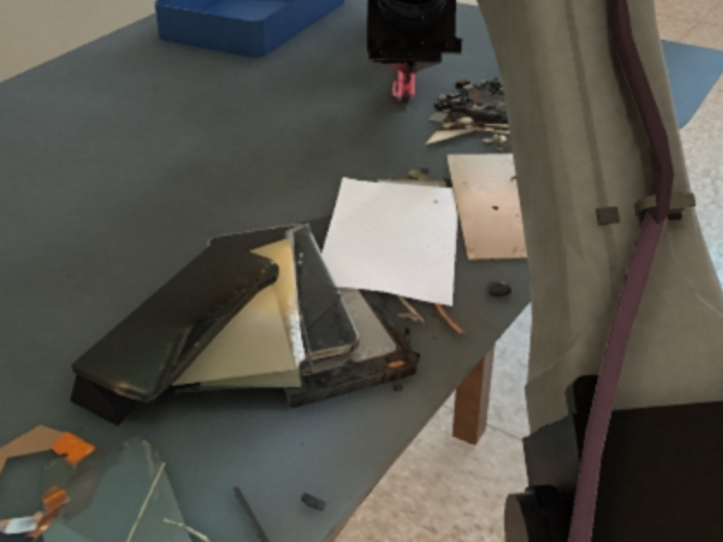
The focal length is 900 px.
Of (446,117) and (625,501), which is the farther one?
(446,117)

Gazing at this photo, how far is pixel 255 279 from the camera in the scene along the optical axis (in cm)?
55.3

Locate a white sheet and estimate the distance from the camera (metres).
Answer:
[424, 221], 0.654 metres

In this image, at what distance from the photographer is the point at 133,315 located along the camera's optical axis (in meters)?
0.523

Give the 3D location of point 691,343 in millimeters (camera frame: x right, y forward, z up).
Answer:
(99, 267, -22)

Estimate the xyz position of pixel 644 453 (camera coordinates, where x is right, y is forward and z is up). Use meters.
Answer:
(0.080, 0.252, -0.052)

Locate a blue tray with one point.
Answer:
[241,11]

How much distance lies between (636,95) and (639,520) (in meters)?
0.129

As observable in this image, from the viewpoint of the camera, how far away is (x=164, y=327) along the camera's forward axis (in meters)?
0.514

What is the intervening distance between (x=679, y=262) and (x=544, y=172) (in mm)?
51

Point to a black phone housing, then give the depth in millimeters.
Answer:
(228,281), 551 millimeters

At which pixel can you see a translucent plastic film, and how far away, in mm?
(95, 537), 424 mm

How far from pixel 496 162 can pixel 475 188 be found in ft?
0.153

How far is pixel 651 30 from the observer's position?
0.301 metres

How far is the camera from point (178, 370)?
484 mm

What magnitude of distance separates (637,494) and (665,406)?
0.027m

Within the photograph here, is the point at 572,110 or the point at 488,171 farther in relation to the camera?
the point at 488,171

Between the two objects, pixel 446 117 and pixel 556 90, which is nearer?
pixel 556 90

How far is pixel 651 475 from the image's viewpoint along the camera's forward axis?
251mm

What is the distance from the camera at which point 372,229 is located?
63.6 cm

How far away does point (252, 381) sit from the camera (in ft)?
1.600
